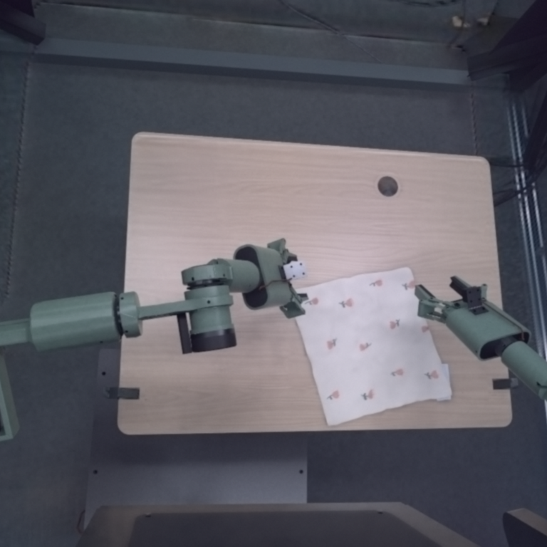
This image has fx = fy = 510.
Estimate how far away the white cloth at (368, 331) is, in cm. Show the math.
Real size ≈ 27.6 cm
Opposite edges: (355, 275), (387, 408)
Size in pixels = √((387 - 355)² + (408 - 275)²) = 137 px
Depth = focal length × real size / size in pixels = 510 × 27.6 / 137 = 102.7 cm
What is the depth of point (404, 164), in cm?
113.9
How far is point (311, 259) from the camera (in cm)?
106.1
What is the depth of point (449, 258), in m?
1.11
